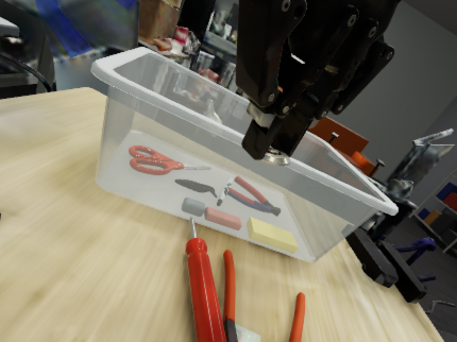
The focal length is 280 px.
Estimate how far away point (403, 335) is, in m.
0.385
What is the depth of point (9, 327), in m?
0.178
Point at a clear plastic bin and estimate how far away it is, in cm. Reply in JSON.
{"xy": [169, 154], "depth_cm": 30.1}
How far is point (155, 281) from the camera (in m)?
0.262
